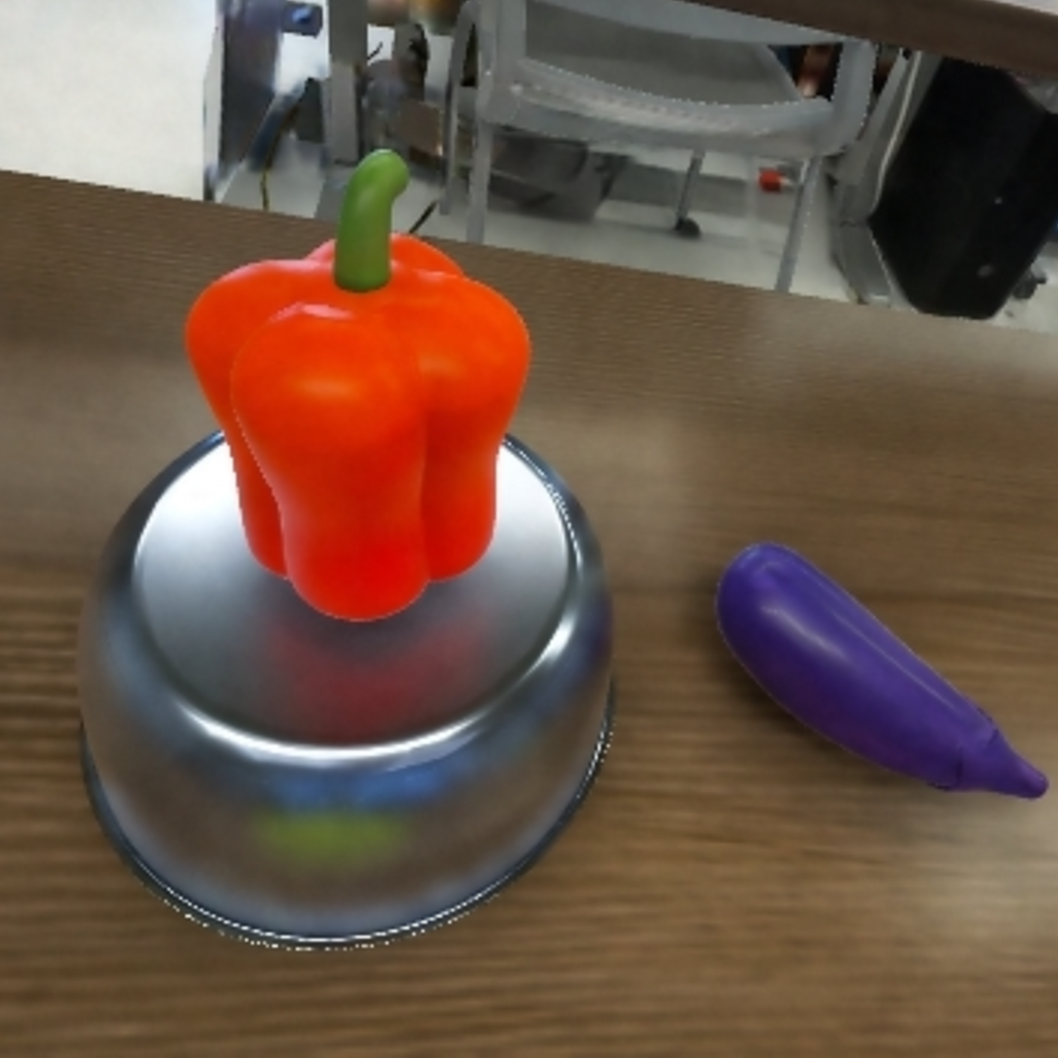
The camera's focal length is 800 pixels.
Q: Planning a pinch grasp on the purple eggplant located at <847, 679>: how wide is it? Tell me briefly.
A: Roughly 2.8 cm.
Q: How long would the purple eggplant located at <847, 679> be if I held it up to a ruler? Tell me briefly.
A: It's 7.7 cm long.
Q: Where along the depth axis is the purple eggplant located at <847, 679>, counting from the camera? Tell me briefly.
A: About 18.2 cm from the camera.
